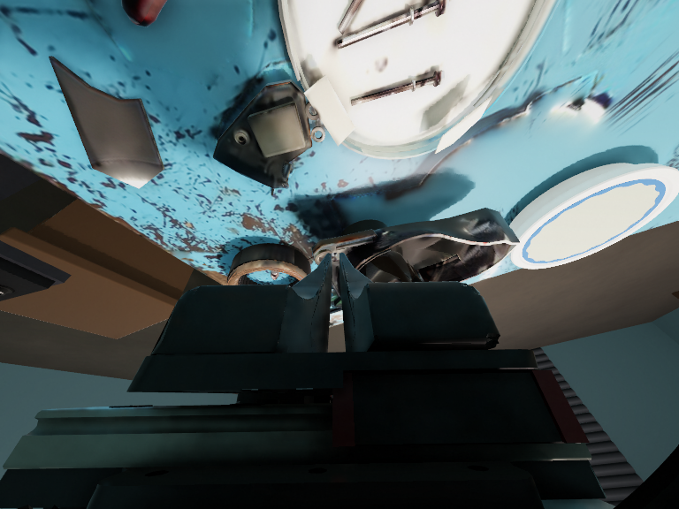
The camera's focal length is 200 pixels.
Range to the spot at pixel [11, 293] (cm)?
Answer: 24.0
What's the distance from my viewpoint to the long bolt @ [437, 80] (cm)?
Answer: 14.7
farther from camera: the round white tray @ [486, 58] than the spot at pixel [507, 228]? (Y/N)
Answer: N
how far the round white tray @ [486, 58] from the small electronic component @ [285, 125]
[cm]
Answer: 15.5
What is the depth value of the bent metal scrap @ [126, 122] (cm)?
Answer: 14.9
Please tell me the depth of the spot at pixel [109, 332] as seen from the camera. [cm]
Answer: 59.4
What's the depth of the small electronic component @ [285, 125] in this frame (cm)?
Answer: 14.5
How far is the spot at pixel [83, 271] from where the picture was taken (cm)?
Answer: 41.4
